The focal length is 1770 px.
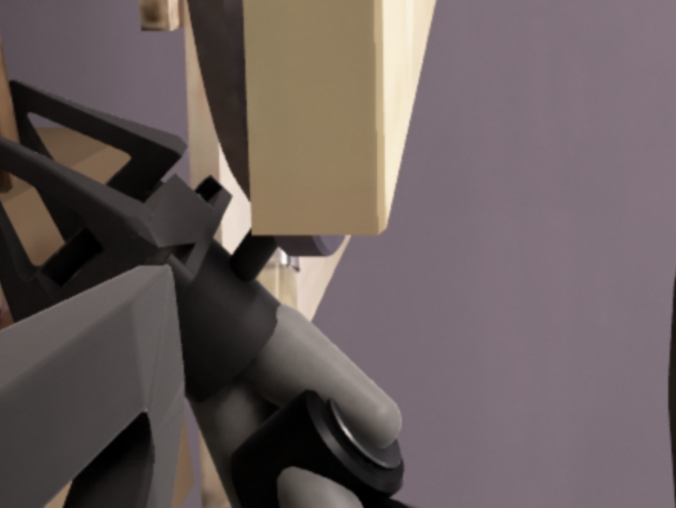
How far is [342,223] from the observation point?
0.23 metres

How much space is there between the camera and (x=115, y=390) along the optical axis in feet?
0.44

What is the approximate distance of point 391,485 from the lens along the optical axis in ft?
2.38

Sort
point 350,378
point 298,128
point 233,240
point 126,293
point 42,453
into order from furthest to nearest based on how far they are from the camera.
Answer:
point 233,240 → point 350,378 → point 298,128 → point 126,293 → point 42,453

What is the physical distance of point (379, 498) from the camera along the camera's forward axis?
719mm

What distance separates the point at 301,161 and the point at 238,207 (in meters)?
0.66

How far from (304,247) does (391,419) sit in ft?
1.31

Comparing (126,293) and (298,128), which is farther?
(298,128)

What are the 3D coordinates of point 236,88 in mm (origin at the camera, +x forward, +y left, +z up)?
(278, 16, 26)

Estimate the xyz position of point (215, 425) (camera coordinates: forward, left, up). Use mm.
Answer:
(748, 51, -72)

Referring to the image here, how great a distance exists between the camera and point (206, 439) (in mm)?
755

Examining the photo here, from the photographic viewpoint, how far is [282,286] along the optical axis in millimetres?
912

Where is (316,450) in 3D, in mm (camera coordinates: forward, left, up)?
(712, 8, -79)

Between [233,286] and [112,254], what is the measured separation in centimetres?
6.4

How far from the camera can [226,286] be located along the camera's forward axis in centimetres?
73.4

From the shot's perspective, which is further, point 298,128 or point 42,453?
point 298,128

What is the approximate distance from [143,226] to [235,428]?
105 millimetres

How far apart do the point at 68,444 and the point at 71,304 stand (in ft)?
0.05

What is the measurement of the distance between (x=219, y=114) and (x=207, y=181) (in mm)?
487

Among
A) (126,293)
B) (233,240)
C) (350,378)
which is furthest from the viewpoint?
(233,240)

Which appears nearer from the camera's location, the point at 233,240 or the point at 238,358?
the point at 238,358

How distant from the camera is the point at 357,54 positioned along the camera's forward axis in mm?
225

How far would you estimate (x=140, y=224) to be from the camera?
0.69m
